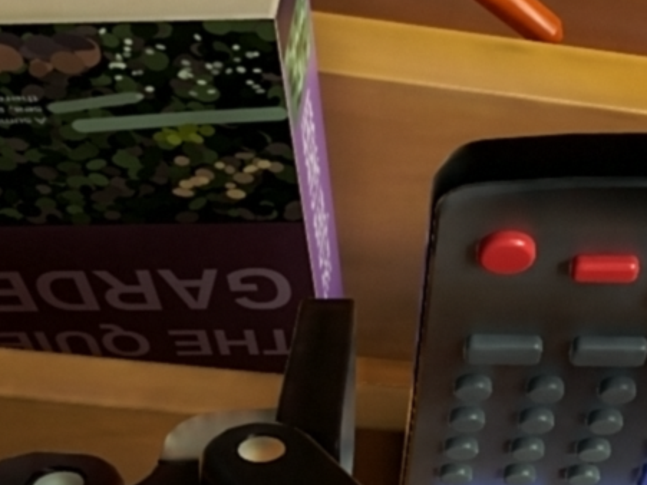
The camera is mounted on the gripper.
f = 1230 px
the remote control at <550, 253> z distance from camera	146 millimetres
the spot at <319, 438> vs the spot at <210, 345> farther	the spot at <210, 345>
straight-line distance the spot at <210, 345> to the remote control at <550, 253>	187 millimetres
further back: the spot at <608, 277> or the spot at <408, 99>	the spot at <408, 99>
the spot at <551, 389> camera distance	171 millimetres
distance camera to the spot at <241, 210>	268 millimetres
